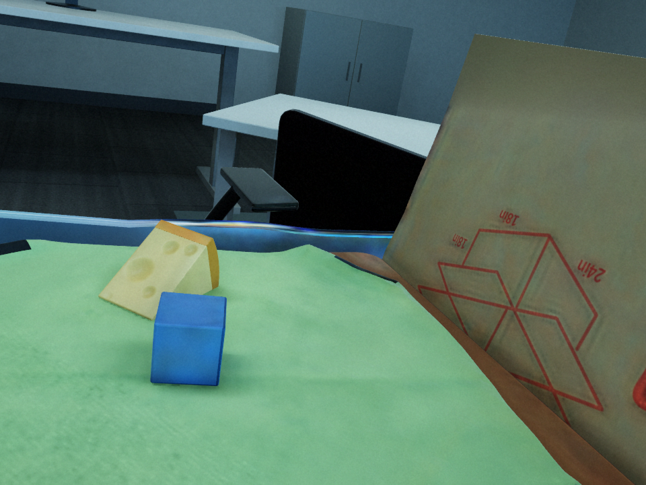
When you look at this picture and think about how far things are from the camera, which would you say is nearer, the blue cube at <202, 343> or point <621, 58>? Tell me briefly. Looks like the blue cube at <202, 343>.
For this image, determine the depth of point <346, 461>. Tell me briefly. Looks like 0.223m.
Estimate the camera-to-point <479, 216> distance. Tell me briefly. 0.356m from the camera.
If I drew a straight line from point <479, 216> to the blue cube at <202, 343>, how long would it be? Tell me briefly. Around 0.191m.
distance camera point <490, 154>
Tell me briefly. Close to 0.356m.
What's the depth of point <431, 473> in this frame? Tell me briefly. The depth is 0.224m.
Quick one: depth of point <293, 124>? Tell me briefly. 1.086m from the camera.
